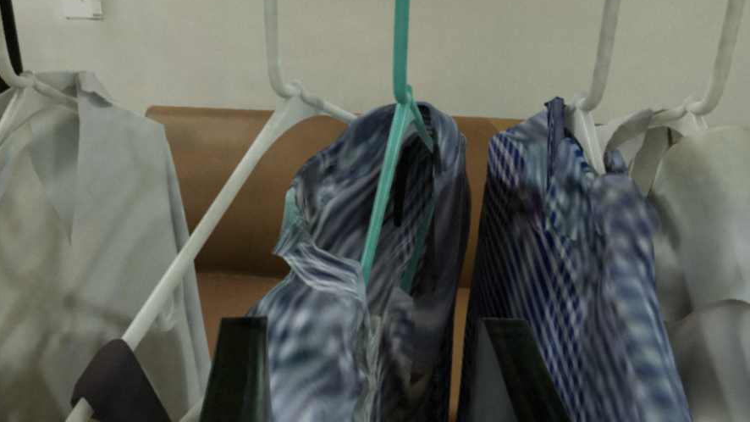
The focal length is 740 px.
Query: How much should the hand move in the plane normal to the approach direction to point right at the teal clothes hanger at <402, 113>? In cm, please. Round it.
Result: right by 3 centimetres, then down by 3 centimetres
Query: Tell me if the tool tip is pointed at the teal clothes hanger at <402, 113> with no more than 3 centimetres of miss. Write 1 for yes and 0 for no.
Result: 0
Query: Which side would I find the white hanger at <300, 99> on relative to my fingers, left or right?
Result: left
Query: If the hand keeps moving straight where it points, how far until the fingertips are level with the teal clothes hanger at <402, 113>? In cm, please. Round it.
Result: 25 centimetres
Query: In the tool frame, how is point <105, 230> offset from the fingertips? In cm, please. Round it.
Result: left by 14 centimetres, then down by 13 centimetres, then forward by 33 centimetres
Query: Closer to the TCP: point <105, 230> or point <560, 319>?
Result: point <560, 319>
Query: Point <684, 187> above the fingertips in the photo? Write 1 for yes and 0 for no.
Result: 1
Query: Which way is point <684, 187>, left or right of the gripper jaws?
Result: right
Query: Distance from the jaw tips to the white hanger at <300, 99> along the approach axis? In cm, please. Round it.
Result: 27 centimetres
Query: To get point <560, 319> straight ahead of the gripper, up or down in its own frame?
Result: down
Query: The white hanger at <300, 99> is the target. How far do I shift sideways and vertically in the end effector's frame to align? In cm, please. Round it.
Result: left by 2 centimetres, then down by 3 centimetres
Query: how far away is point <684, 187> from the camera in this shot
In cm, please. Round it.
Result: 32 centimetres
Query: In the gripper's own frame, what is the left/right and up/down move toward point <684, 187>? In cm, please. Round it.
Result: right by 15 centimetres, then down by 4 centimetres
